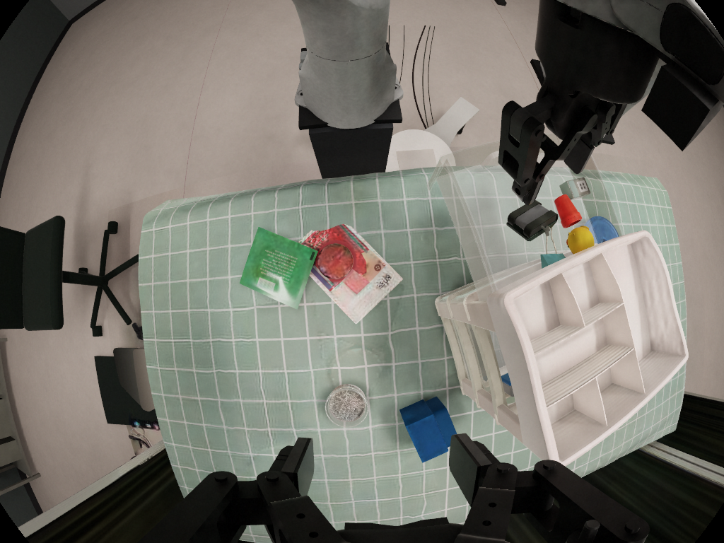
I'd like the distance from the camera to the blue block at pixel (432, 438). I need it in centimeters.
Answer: 33.4 centimeters
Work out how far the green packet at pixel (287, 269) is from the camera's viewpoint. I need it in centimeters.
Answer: 41.2 centimeters
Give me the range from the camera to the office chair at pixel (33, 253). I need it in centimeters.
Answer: 66.4 centimeters
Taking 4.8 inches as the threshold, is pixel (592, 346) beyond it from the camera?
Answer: yes
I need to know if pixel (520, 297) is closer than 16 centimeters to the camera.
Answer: no
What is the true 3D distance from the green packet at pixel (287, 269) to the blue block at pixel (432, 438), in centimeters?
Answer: 30.4 centimeters
